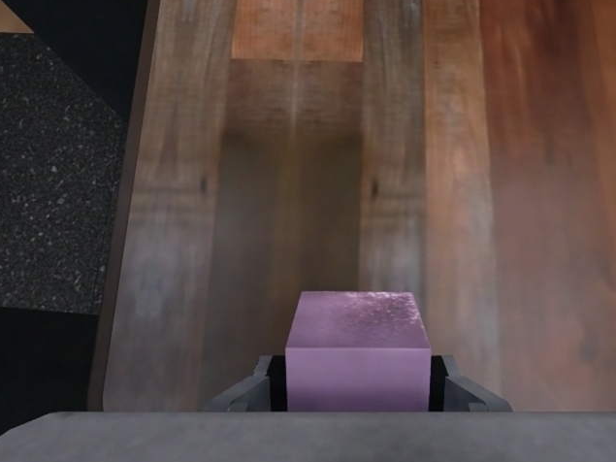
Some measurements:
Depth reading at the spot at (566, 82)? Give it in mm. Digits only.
341
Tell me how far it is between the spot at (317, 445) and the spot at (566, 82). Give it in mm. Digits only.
357
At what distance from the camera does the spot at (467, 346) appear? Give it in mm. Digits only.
301
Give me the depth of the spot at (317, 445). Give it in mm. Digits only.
117
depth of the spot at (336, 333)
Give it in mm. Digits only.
157
